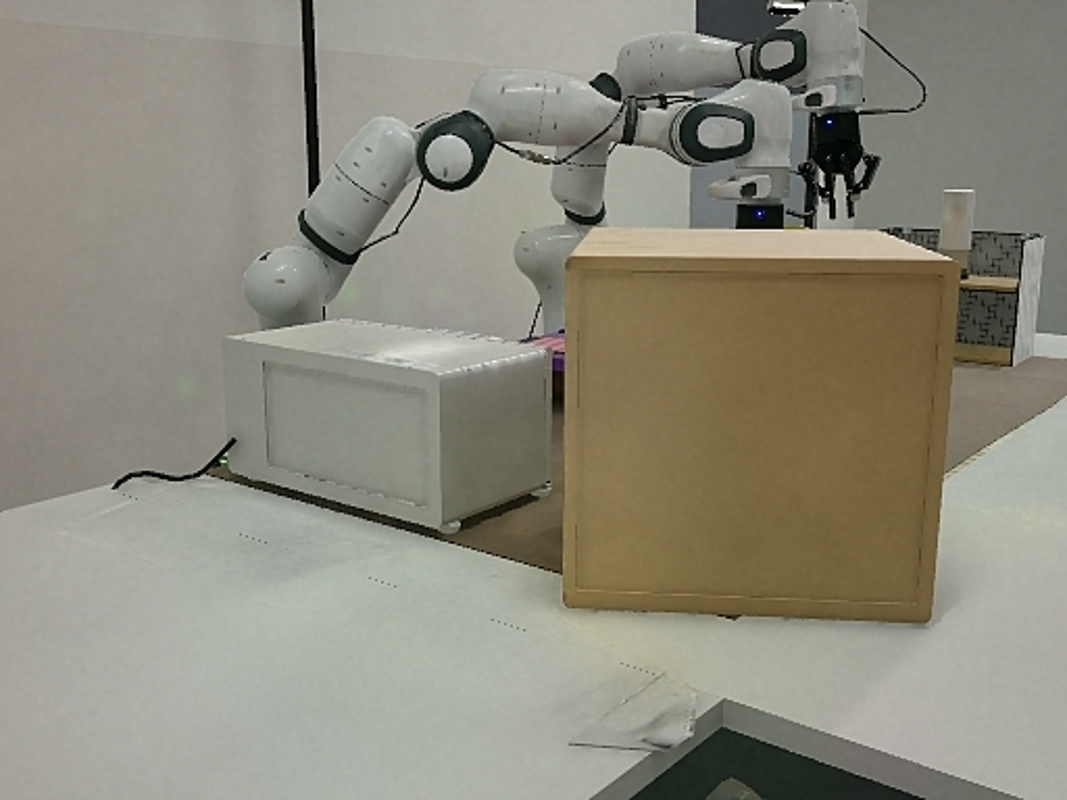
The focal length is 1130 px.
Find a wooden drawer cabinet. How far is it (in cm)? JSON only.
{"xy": [763, 434], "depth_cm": 100.2}
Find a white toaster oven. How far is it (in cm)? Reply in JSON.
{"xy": [417, 455], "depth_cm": 124.5}
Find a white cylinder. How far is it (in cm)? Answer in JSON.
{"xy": [953, 234], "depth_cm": 227.6}
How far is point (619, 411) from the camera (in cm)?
101.2
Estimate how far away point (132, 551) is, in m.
1.210
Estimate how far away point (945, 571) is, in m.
1.155
